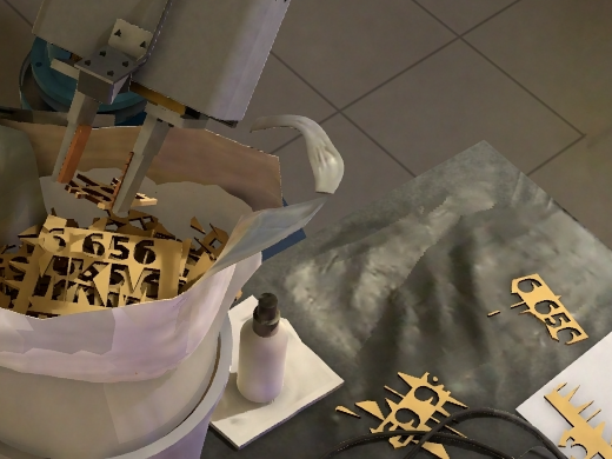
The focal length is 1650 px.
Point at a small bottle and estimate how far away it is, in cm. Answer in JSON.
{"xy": [266, 381], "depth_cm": 124.4}
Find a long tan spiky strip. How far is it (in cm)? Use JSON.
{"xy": [583, 434], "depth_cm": 126.9}
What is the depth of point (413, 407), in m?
1.278
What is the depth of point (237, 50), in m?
0.955
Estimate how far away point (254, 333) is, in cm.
121.3
